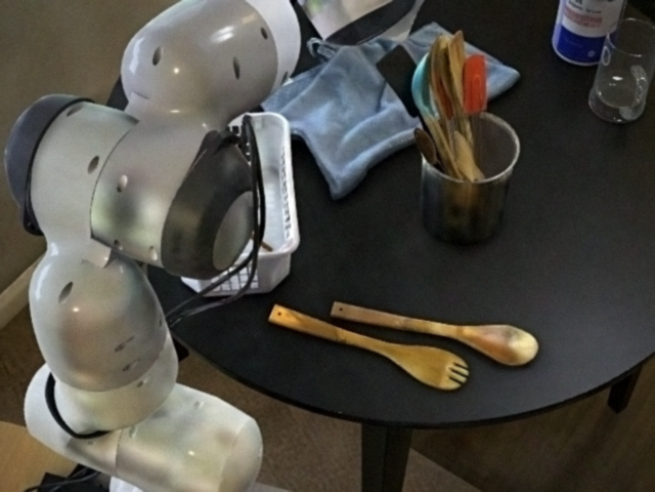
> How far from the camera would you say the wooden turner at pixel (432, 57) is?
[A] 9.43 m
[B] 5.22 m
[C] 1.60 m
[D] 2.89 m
C
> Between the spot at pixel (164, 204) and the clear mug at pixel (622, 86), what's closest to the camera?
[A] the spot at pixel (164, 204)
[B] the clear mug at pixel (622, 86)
A
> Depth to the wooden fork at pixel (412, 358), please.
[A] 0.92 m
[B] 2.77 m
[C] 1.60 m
C
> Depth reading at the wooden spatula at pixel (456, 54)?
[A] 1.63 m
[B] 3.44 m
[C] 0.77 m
A
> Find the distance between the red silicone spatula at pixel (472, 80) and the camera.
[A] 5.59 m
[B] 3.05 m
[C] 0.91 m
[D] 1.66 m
D
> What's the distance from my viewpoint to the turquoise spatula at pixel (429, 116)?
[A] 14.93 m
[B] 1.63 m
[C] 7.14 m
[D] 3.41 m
B
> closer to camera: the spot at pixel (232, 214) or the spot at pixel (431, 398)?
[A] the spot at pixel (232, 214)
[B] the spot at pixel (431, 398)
A
